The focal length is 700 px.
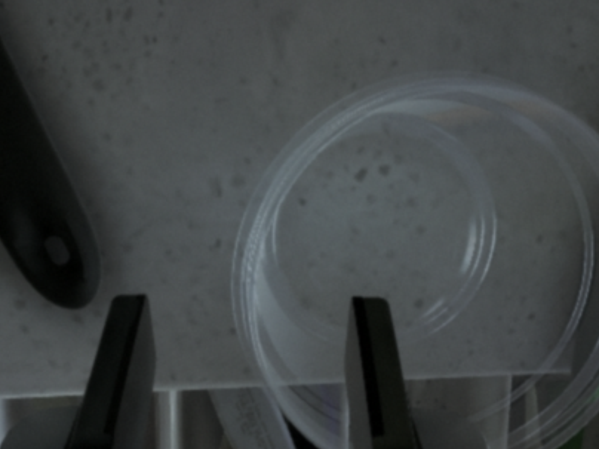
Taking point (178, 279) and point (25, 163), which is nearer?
point (25, 163)

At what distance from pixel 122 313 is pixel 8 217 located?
0.335 ft

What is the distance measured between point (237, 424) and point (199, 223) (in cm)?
17.5

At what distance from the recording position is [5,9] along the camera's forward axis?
8.63 inches

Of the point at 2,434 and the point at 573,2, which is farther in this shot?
the point at 2,434

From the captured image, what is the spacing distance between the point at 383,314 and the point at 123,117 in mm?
134

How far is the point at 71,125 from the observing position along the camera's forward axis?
0.229 metres

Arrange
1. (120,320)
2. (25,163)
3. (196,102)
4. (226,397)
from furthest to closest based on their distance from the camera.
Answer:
(226,397) → (196,102) → (25,163) → (120,320)

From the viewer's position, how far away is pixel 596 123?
0.255m

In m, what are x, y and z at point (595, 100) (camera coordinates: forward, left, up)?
(0.254, -0.105, 0.044)

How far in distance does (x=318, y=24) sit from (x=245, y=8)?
0.025 m

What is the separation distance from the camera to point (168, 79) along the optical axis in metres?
0.231

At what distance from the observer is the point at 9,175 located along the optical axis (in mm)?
210

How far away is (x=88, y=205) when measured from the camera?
234mm

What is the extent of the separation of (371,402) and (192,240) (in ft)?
0.453

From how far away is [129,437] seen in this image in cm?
11.9

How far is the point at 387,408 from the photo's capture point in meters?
0.114

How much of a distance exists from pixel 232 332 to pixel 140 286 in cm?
3.7

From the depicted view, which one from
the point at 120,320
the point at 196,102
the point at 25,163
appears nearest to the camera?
the point at 120,320

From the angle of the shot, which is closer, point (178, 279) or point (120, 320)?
point (120, 320)

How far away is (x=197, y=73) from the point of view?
0.232 meters

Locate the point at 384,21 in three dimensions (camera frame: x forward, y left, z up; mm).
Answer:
(237, -29, 68)

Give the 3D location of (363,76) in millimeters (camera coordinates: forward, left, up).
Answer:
(240, -22, 50)
